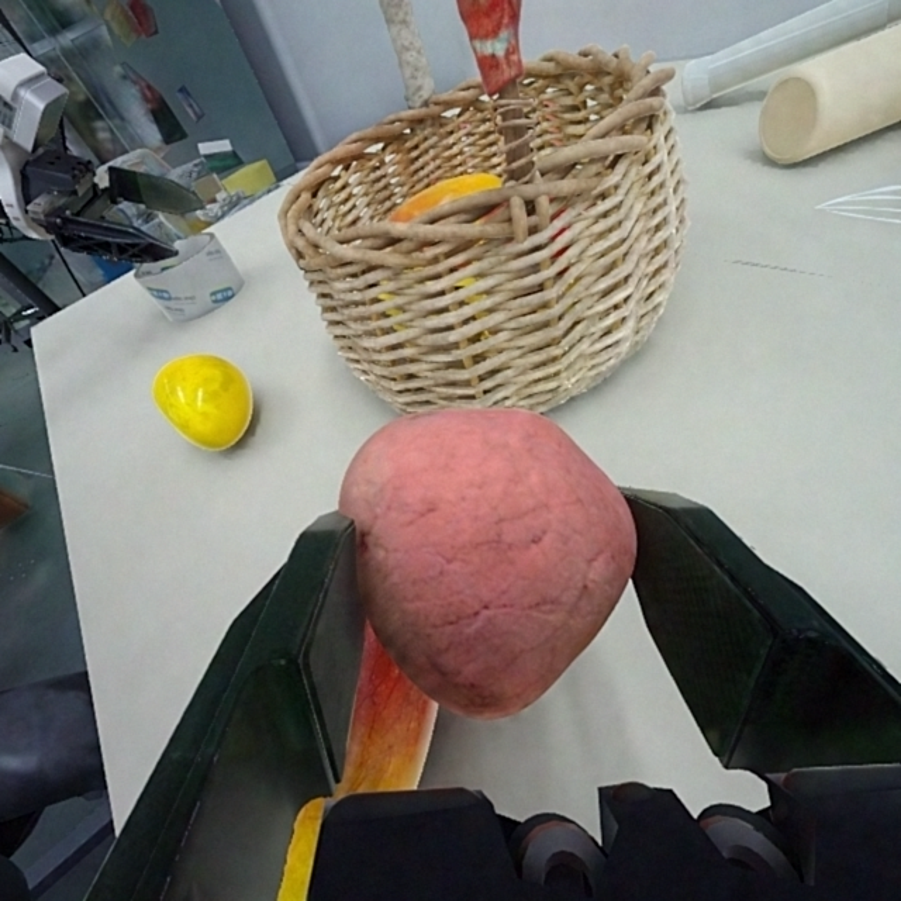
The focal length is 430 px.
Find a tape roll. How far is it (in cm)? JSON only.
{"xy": [189, 279], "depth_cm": 40.6}
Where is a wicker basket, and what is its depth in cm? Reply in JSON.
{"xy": [424, 377], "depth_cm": 20.6}
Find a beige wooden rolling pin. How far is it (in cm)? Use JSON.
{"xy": [808, 121], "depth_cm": 28.7}
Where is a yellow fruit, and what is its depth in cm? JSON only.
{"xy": [197, 408], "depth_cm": 24.1}
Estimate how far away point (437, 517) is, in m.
0.065
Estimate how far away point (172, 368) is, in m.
0.252
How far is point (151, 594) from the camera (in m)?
0.218
